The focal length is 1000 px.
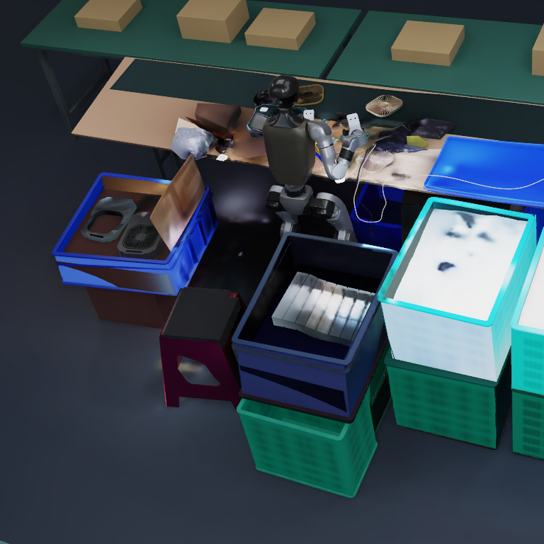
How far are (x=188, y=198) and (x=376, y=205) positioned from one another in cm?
118.5

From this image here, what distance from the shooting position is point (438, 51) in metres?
4.896

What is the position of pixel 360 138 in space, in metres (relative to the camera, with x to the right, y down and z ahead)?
(0.372, -0.563, 4.233)

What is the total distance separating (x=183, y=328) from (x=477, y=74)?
187.9 cm

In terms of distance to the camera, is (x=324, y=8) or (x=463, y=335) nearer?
(x=463, y=335)

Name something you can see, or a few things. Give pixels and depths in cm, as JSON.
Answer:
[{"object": "blue crate", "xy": [184, 270], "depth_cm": 465.3}, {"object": "tall crate", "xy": [466, 350], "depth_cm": 385.0}, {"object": "plastic bag", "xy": [189, 144], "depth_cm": 472.3}, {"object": "stool", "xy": [195, 320], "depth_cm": 439.0}, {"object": "blue tray", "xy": [495, 162], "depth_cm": 435.8}]

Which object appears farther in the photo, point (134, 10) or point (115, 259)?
point (134, 10)

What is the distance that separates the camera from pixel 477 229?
406.5cm

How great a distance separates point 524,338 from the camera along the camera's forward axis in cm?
365.8

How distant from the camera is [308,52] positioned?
17.112 feet

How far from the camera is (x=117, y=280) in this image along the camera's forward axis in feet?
15.439

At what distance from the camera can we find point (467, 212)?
4.143 meters

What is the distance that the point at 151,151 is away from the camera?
562.8 cm

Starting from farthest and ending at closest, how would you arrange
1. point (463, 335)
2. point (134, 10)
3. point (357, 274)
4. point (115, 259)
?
point (134, 10) > point (115, 259) > point (357, 274) > point (463, 335)

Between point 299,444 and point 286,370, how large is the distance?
1.229ft

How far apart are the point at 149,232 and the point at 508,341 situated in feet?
5.691

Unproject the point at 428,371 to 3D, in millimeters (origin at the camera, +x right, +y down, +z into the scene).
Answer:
(625, 398, 4017)

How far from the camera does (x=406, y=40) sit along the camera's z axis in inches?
197.14
